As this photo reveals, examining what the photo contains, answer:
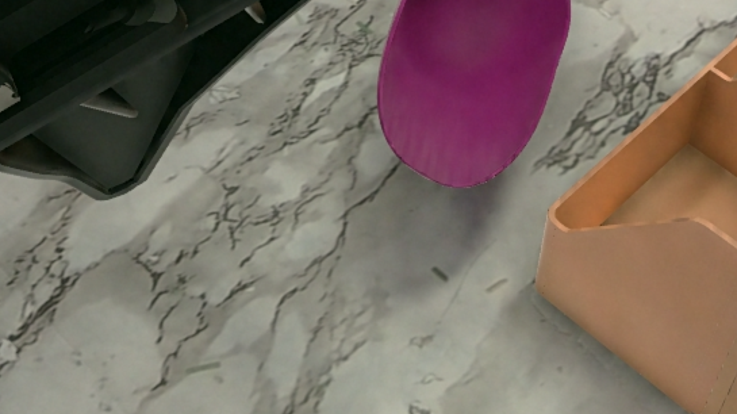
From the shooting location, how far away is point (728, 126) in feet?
1.482

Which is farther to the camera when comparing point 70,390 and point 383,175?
point 383,175

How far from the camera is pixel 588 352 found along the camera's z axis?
431 mm

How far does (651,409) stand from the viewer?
0.419m

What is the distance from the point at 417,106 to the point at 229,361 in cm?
10.5

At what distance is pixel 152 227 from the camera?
460 millimetres

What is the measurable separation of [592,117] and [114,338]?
186 millimetres

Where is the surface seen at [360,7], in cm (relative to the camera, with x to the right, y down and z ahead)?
(-0.3, -7.6, 51.6)

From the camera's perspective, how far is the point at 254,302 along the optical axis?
0.443 metres

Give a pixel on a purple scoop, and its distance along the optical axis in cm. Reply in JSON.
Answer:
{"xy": [460, 94], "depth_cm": 48.0}

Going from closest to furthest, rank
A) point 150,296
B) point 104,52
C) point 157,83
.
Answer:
1. point 104,52
2. point 157,83
3. point 150,296

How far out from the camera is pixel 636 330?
410 millimetres

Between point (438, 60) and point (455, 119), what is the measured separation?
4.4 centimetres

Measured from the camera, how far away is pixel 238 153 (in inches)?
18.80

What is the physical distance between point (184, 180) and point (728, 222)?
18.8 cm

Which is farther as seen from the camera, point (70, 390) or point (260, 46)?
point (260, 46)

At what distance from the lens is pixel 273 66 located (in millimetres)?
500

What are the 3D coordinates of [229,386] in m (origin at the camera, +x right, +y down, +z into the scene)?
(-0.044, 0.057, 0.426)
